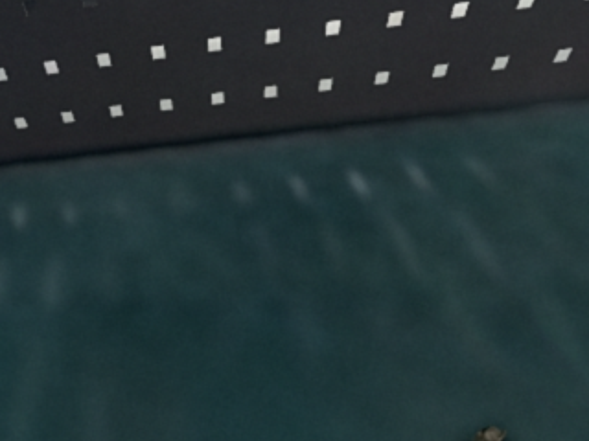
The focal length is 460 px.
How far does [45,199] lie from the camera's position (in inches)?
11.87

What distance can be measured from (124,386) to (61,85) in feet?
0.726

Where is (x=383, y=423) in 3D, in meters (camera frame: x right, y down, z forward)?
(0.033, 0.091, 0.208)

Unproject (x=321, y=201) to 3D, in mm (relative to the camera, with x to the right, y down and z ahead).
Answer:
(7, -9, 315)

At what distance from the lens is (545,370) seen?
238mm

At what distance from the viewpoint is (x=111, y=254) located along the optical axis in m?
0.267

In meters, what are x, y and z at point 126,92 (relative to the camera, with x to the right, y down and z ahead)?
(-0.127, -0.090, 0.320)

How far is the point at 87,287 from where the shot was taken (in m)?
0.246

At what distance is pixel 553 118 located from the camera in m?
0.390

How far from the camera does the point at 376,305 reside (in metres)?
0.256

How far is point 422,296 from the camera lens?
263 millimetres

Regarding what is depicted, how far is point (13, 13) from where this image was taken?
0.269 m

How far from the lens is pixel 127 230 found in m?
0.284
